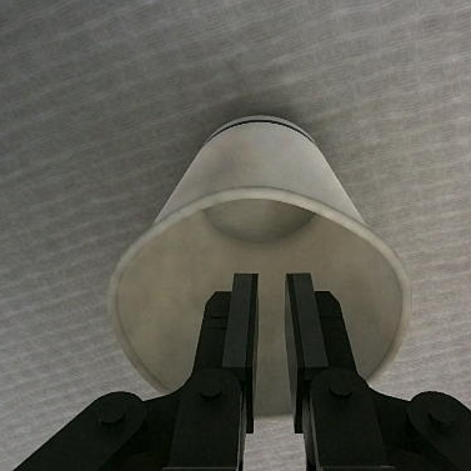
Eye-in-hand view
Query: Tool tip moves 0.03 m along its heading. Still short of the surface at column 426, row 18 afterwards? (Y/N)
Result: Y
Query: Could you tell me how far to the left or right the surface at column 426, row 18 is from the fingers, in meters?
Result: 0.053 m right
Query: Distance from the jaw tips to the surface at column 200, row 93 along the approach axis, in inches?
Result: 2.8 in
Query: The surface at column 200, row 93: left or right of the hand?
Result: left
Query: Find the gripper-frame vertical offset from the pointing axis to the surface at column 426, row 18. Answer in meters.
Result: 0.068 m up
